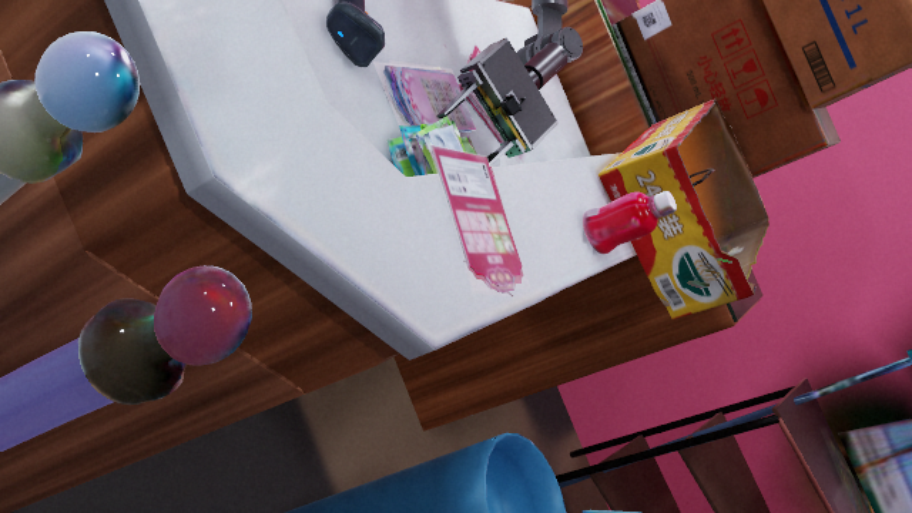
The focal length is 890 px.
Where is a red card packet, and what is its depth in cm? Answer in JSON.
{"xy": [470, 221], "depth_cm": 112.2}
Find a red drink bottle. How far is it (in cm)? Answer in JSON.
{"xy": [607, 230], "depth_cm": 139.4}
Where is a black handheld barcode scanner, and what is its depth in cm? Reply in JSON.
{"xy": [369, 36], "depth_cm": 128.1}
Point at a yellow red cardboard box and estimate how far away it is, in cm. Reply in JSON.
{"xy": [716, 184], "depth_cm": 192.5}
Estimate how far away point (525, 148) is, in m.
1.41
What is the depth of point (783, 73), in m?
1.84
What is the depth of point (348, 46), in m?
1.30
